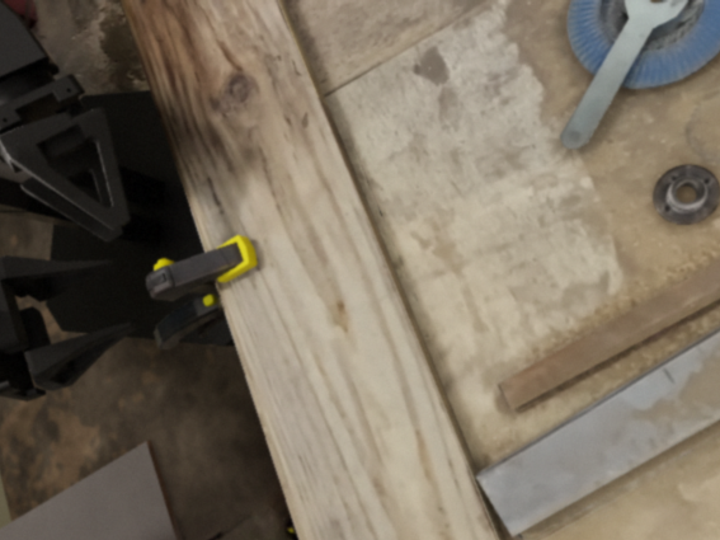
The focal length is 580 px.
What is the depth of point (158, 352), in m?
1.660
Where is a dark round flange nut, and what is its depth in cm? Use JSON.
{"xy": [674, 211], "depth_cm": 39.2}
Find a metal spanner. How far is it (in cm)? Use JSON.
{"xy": [617, 57], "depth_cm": 39.8}
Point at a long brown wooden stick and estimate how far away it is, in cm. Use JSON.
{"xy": [607, 338], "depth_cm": 39.8}
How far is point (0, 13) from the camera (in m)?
0.390
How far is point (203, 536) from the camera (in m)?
1.575
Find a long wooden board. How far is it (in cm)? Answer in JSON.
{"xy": [321, 336], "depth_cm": 45.6}
